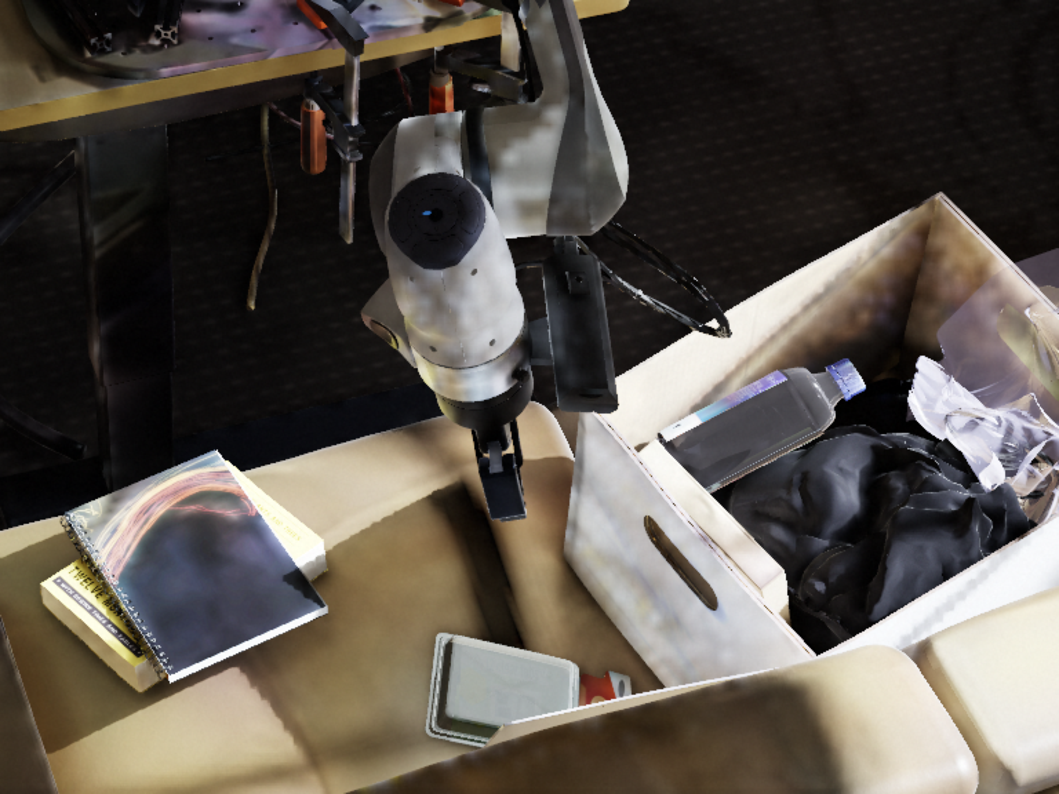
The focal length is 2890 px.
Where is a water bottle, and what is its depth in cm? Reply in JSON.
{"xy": [738, 433], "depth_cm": 246.7}
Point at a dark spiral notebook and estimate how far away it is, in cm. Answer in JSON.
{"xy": [215, 576], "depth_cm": 247.5}
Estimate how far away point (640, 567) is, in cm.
245.0
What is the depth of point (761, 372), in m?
2.574
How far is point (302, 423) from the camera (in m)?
3.155
